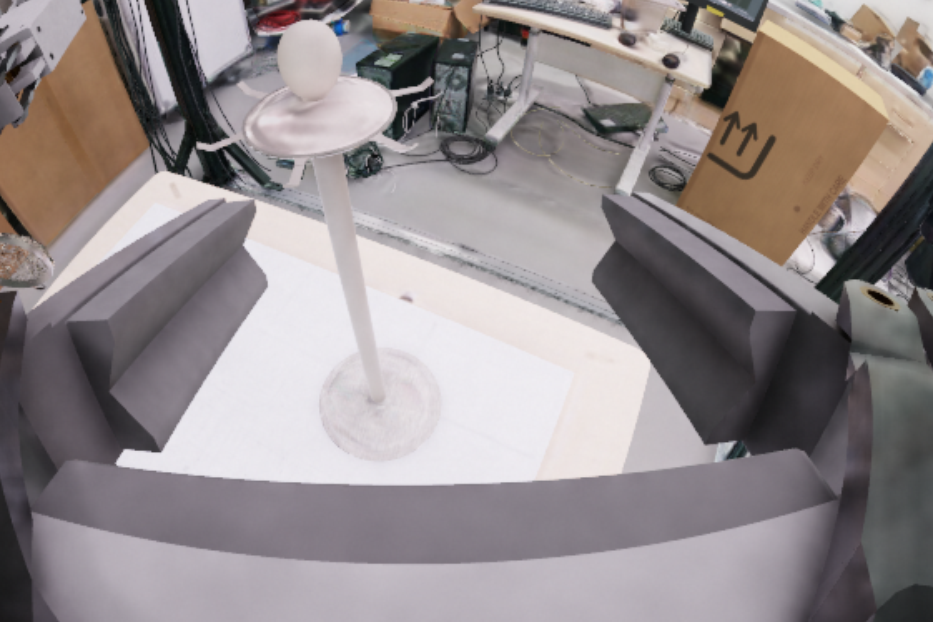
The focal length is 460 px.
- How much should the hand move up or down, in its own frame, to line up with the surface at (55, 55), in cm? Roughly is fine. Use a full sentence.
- The gripper's vertical error to the surface at (55, 55), expressed in its own frame, is 9 cm up.
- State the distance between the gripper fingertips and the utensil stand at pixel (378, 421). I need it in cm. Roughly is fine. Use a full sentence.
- The straight-line distance between the gripper tips and the utensil stand at pixel (378, 421) is 43 cm.
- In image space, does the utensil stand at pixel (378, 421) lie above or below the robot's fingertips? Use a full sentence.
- In the shot, the utensil stand at pixel (378, 421) is below the robot's fingertips.
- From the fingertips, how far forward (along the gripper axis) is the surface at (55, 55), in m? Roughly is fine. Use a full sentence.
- The surface at (55, 55) lies ahead of the gripper tips, along the gripper axis, by 0.16 m.
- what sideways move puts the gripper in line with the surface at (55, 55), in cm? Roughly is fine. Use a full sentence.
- The left-right offset of the surface at (55, 55) with respect to the end effector is 25 cm left.
